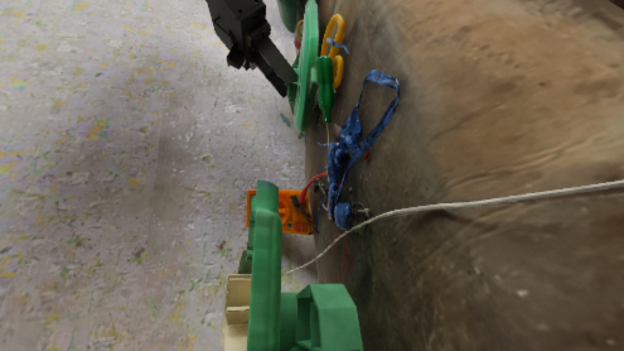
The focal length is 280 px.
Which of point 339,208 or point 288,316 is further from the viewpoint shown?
point 339,208

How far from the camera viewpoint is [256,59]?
49.1 centimetres

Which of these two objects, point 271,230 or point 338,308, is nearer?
point 338,308

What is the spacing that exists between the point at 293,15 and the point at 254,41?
0.763 ft

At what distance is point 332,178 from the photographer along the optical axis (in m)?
0.320

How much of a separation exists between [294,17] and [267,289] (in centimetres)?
58.8

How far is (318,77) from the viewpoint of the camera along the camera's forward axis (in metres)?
0.340

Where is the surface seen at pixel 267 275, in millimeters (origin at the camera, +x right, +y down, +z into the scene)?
(-29, 69, 187)

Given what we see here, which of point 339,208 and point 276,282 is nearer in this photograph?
point 276,282

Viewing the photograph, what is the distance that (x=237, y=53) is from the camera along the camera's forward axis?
45.0cm

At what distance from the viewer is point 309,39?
0.403 metres

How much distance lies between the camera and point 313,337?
7.01 inches

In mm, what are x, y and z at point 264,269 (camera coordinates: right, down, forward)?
(-32, 64, 187)

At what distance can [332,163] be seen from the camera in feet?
1.064

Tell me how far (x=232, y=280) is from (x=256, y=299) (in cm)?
6.4

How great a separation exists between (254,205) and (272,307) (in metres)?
0.090

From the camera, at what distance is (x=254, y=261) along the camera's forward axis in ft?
0.613
